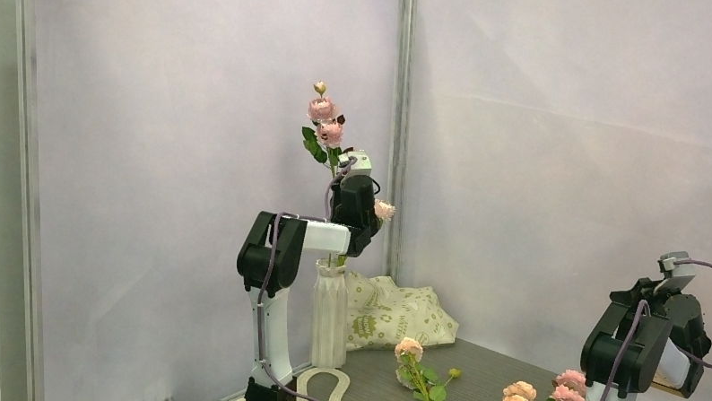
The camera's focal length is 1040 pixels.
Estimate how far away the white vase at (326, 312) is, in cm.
236.9
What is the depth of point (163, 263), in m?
2.089
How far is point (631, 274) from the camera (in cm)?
223.9
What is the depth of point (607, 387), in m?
1.503
